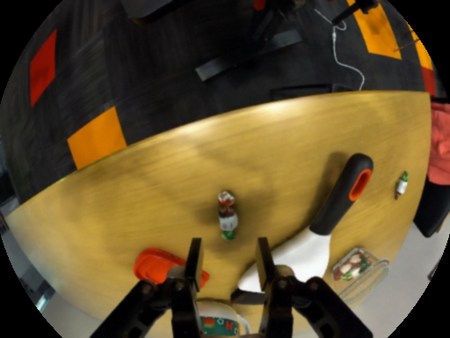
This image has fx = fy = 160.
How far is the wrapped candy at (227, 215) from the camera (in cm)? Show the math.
True size ~ 1.8 cm
Endpoints: (218, 217), (236, 215)
Size in pixels = sqrt((236 - 218)**2 + (217 - 215)**2) = 18 px
Depth = focal length * true size / size in pixels = 160 * 1.8 / 18 = 16.0 cm
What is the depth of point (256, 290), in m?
0.19
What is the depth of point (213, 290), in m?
0.23
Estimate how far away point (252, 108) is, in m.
0.14
